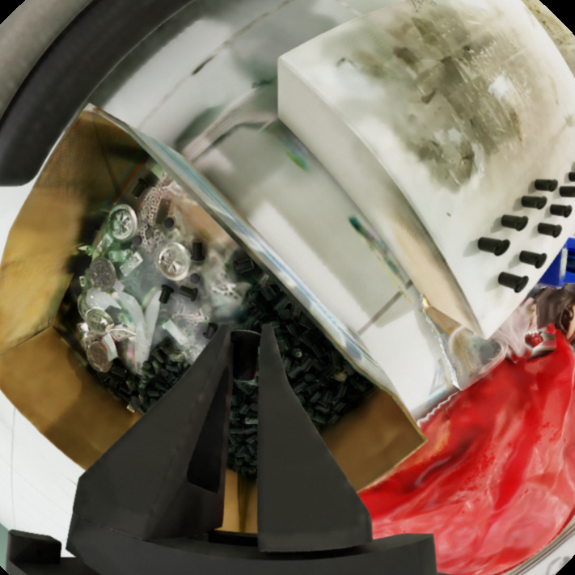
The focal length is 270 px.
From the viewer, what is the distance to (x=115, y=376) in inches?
10.05

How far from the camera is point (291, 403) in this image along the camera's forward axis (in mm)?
61

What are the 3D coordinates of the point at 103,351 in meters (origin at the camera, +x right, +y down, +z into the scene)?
(-0.208, 0.071, 0.248)

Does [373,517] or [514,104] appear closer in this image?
[514,104]

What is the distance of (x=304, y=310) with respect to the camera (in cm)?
14.4

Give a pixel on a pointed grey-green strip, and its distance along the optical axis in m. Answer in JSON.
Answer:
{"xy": [150, 310], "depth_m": 0.245}

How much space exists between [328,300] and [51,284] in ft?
0.936

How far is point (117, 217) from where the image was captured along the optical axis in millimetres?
219

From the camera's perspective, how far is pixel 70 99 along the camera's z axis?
4.94 inches

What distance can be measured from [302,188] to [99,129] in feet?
0.564

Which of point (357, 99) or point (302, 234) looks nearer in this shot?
point (357, 99)

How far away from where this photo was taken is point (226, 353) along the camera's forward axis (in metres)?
0.091

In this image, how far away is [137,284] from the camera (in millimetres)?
239

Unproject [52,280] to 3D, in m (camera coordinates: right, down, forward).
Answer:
(-0.236, -0.009, 0.198)

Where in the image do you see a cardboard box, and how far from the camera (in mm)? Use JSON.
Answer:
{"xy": [372, 446], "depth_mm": 210}

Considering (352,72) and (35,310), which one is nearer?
(352,72)

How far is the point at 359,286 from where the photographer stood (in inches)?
10.03

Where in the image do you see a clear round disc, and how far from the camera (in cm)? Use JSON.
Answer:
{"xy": [176, 264], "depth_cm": 23.5}

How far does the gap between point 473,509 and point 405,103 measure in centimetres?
38.1

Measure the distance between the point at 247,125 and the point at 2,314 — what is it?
0.927 ft
